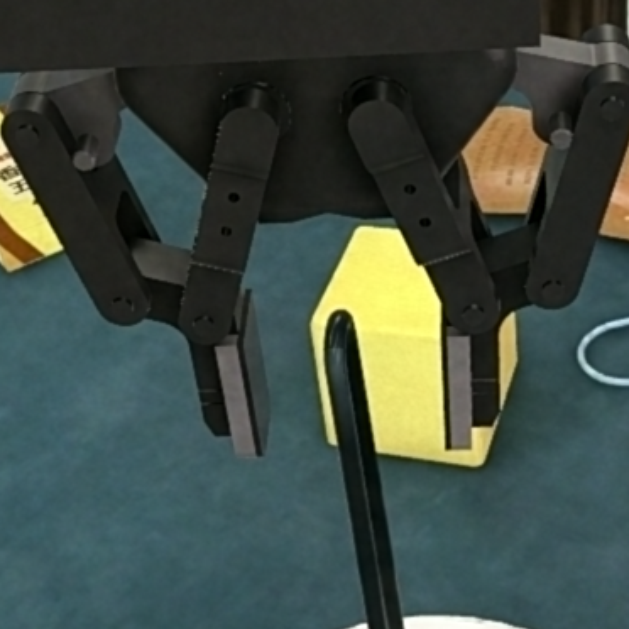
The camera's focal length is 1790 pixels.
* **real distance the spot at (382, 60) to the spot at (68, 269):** 57.1 cm.
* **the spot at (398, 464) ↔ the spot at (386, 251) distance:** 9.4 cm.
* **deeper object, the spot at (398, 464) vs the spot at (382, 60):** The spot at (398, 464).
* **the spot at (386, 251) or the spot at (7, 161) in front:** The spot at (386, 251).
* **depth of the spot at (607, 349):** 83.1 cm.
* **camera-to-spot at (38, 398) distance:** 84.2 cm.
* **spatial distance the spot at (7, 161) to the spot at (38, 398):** 17.6 cm.
